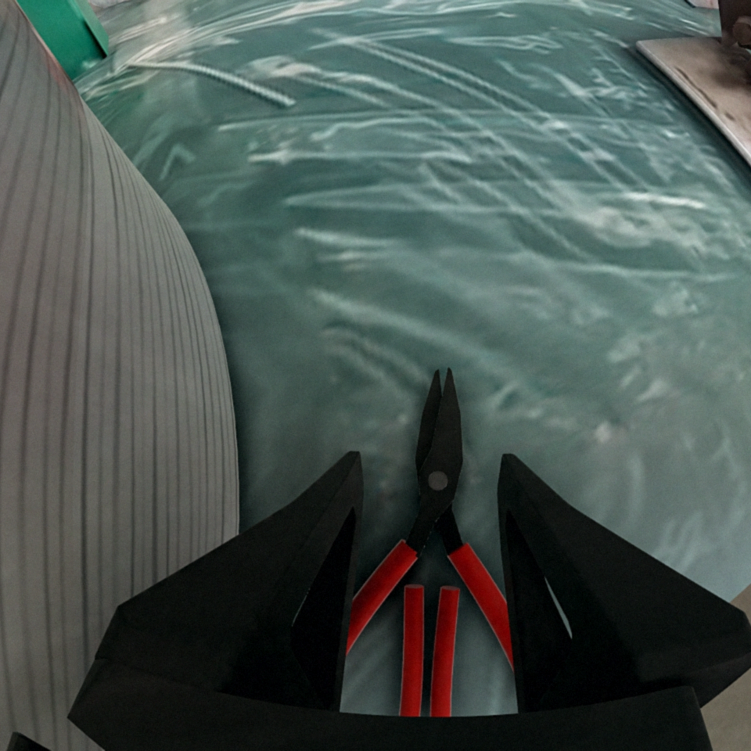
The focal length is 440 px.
What forward advance puts the fingertips level with point (346, 50) in inches? Format: JSON
Answer:
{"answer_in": 6}
Do we move right or left to line up with point (346, 50)? Format: JSON
Answer:
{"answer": "left"}
Compute the up-down displacement of point (346, 50) from the gripper's pointing axis in the tool frame. Answer in inches. Format: JSON Use signs: + is up.
Answer:
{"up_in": 5}
